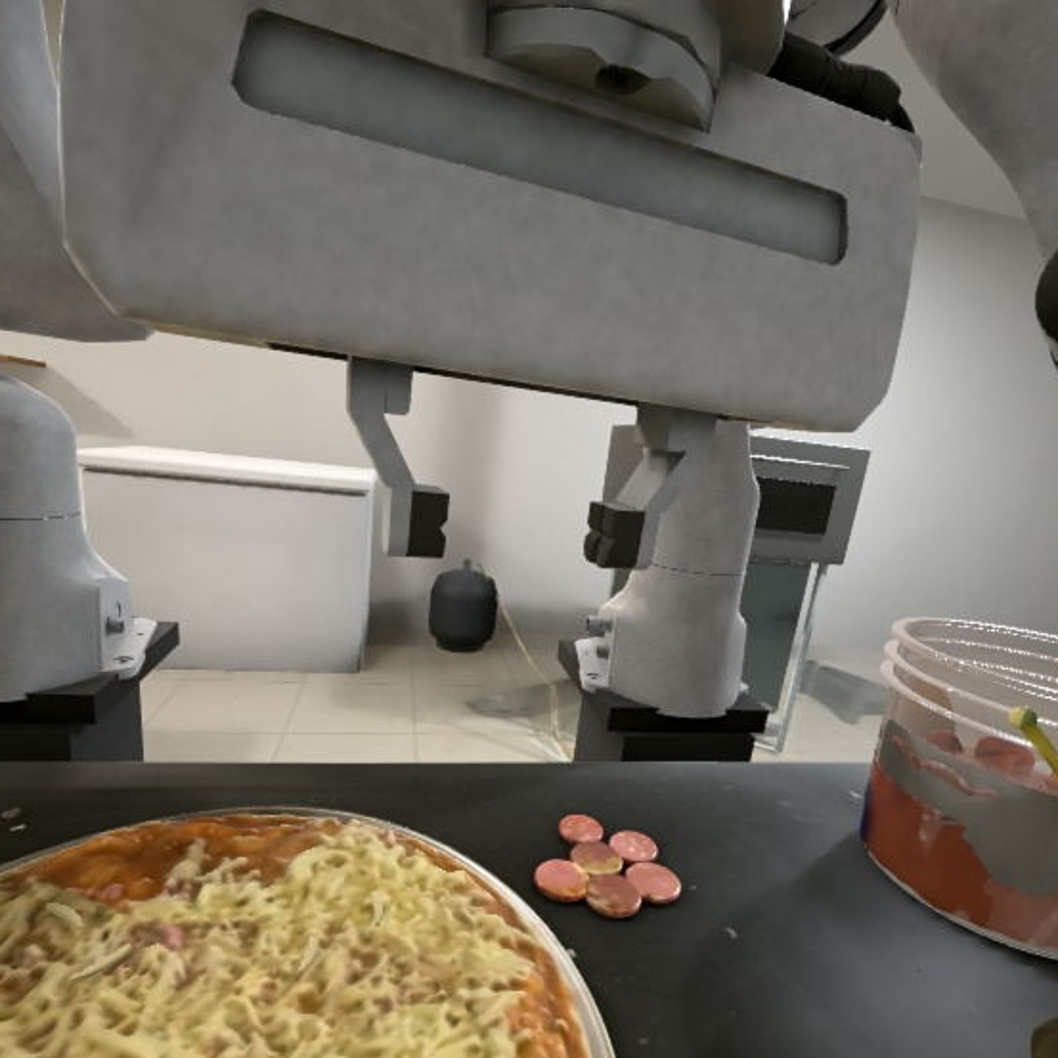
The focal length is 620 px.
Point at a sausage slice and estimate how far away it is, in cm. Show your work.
Pixel: (551, 879)
Edge pixels: (535, 874), (585, 885)
Apparent size = √((585 - 535)² + (885 - 874)²) = 51 px
Real size ≈ 3.0 cm
Depth = focal length × real size / apparent size = 620 × 3.0 / 51 = 36.5 cm
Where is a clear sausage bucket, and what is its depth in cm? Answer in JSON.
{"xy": [1030, 840], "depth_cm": 35.0}
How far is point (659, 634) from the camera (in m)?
0.604
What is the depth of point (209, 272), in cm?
11.9
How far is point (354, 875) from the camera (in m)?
0.340
